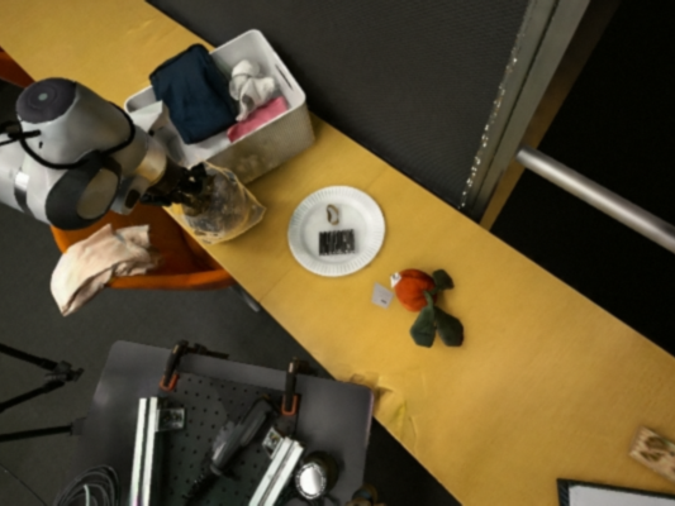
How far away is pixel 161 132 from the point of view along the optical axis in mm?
1016

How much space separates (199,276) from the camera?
3.297 feet

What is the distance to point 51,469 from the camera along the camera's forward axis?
1519 millimetres

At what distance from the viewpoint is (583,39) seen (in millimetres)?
487

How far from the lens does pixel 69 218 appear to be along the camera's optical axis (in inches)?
17.95

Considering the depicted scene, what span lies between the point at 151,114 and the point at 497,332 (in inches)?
29.30

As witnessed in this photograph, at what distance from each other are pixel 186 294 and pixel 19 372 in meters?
0.85

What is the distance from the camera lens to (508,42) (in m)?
0.50

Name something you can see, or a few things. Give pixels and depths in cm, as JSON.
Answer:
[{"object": "light pink cloth", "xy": [139, 256], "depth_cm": 94.5}, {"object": "white paper plate", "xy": [371, 237], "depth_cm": 84.5}, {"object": "white cloth", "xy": [262, 89], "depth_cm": 96.5}, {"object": "orange-red plush toy", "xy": [414, 282], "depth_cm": 73.1}, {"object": "dark blue cloth", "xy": [207, 95], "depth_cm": 90.5}, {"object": "shiny silver cylinder", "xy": [308, 476], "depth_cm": 62.5}]

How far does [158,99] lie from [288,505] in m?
0.94

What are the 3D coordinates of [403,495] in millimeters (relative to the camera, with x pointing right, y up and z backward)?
(230, -852, -1308)

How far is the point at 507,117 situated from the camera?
0.59 m

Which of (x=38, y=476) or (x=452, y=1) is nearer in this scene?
(x=452, y=1)

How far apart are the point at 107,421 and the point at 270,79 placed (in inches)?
35.25

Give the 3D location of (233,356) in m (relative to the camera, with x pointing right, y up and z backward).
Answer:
(-0.441, -0.437, -1.568)

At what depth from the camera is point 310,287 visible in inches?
32.90

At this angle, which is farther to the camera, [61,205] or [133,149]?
[133,149]

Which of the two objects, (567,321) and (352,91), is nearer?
(567,321)
